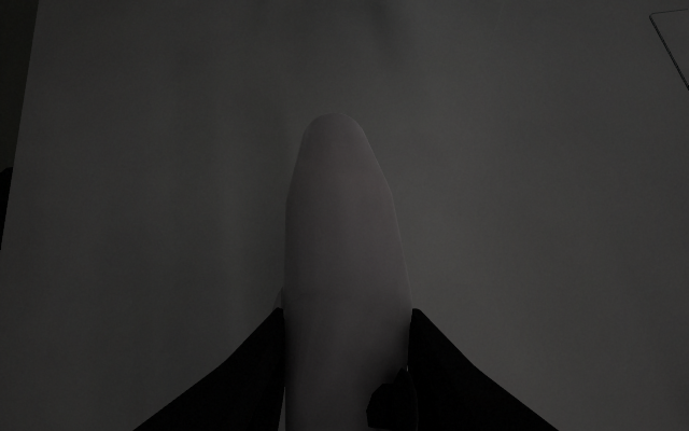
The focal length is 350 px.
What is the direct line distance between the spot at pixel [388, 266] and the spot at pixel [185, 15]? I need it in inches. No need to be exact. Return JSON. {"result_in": 14}
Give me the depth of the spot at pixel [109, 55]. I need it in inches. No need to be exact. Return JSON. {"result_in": 13}
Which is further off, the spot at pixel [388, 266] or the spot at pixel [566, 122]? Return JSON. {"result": "spot at pixel [566, 122]"}
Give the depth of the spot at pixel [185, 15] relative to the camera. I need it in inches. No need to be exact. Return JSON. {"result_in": 13}
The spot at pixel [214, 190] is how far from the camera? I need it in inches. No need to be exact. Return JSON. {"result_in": 11}
